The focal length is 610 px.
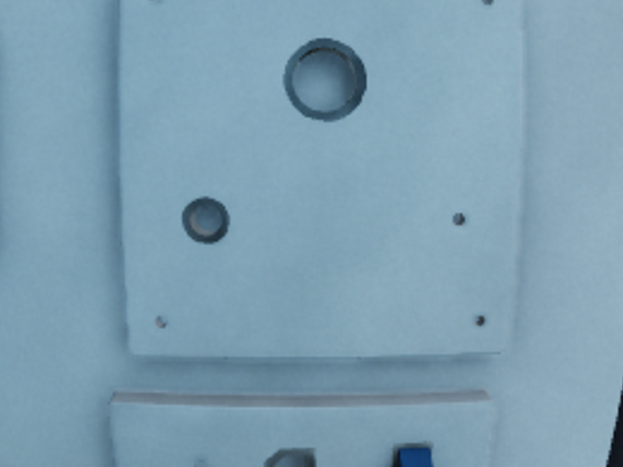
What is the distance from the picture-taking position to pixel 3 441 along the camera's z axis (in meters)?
0.18

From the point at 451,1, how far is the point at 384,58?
0.03 metres

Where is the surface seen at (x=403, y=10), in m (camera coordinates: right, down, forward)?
(0.025, -0.059, 0.153)

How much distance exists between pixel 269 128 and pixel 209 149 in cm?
1.7

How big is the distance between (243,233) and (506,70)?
85mm

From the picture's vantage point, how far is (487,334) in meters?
0.17

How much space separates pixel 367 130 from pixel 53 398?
0.13 m

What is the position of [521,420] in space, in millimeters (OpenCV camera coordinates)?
(69, 61, 183)

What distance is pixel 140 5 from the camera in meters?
0.15

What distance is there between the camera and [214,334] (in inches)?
6.52

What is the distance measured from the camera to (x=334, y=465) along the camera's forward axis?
0.17 meters

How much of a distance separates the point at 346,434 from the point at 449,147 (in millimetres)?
88

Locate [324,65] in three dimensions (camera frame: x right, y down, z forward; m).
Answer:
(0.004, -0.046, 0.162)

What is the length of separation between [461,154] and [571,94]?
4.3 cm

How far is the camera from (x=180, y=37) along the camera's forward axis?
0.15 m

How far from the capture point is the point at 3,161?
0.538 ft

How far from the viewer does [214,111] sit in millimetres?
156

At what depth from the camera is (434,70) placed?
0.16 metres
